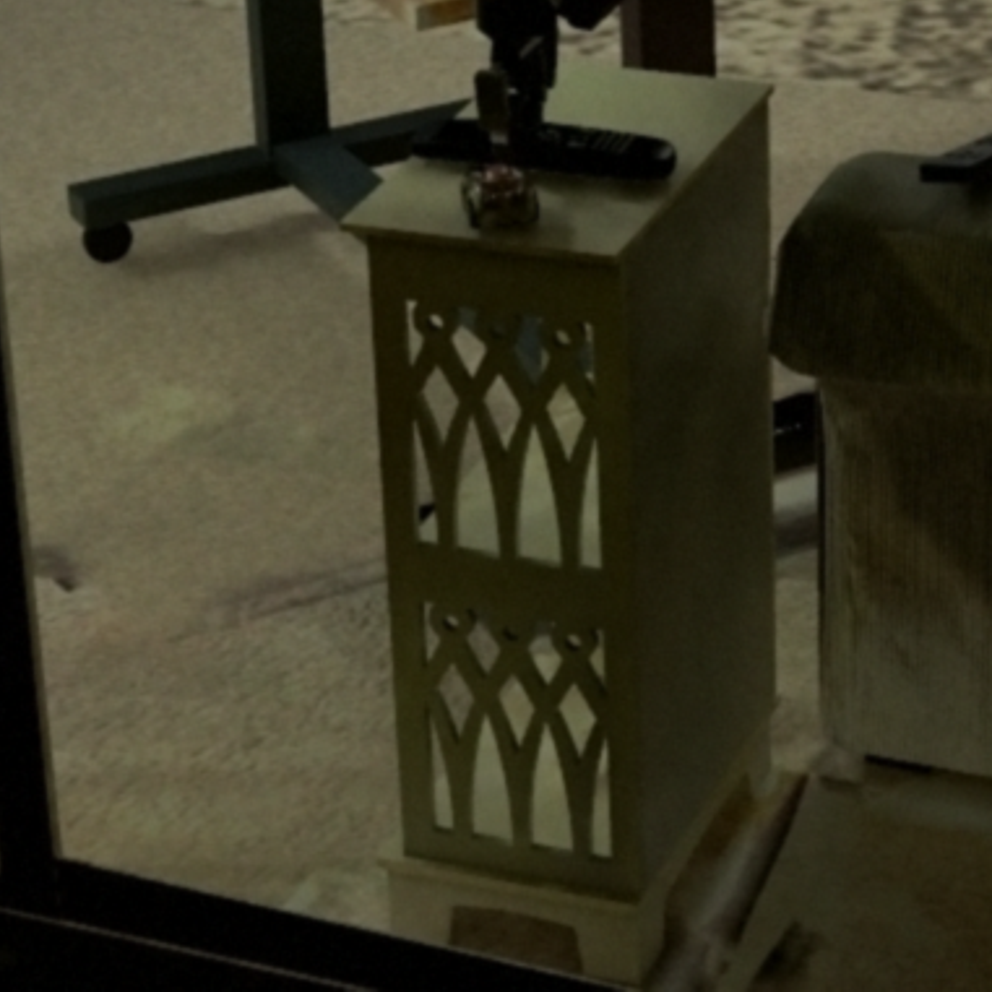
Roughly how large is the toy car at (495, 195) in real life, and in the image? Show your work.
True size ≈ 6.5 cm
Endpoints: (460, 201), (533, 189)
Size in the image = √((533 − 460)² + (201 − 189)²) = 74 px
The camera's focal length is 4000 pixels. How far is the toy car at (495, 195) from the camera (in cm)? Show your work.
Distance from the camera = focal length × true size / size in the image = 4000 × 6.5 / 74 = 351.4 cm
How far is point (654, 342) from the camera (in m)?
3.54
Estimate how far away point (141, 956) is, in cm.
381.3
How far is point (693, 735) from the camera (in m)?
3.79
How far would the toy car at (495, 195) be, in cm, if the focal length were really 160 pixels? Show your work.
Distance from the camera = focal length × true size / size in the image = 160 × 6.5 / 74 = 14.1 cm
